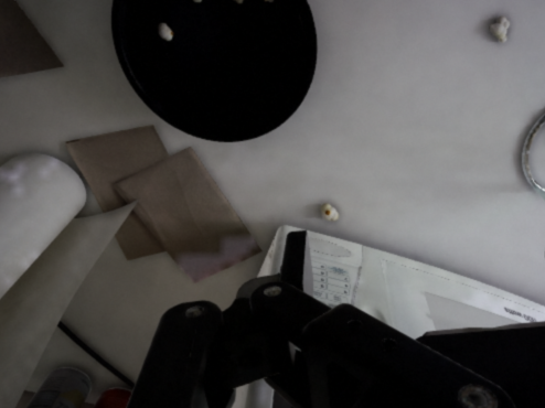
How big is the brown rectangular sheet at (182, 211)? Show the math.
True size: about 16.2 cm
Opposite edges: (152, 166), (222, 270)
Apparent size = sqrt((222 - 152)^2 + (270 - 166)^2) = 125 px
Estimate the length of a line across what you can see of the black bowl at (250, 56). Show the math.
True size: about 17.8 cm
Opposite edges: (120, 65), (315, 65)
Apparent size = 315 - 120 = 195 px
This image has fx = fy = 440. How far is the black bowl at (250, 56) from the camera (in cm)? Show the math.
Depth = focal length * true size / apparent size = 440 * 17.8 / 195 = 40.2 cm
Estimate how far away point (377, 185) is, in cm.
52.7
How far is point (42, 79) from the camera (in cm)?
45.6
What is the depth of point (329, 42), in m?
0.45
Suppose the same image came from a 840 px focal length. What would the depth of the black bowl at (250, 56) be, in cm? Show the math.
Depth = focal length * true size / apparent size = 840 * 17.8 / 195 = 76.7 cm
